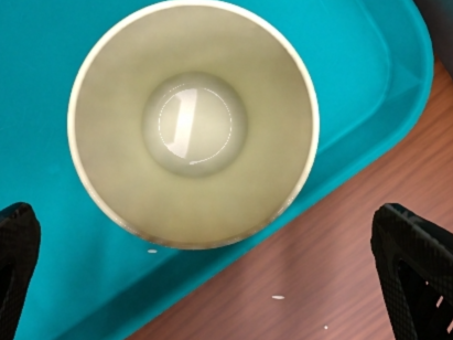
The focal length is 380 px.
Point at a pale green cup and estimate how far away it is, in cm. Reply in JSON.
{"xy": [201, 167], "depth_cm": 19.7}
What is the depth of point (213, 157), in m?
0.198
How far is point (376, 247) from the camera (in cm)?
10.3
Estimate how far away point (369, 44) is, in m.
0.207
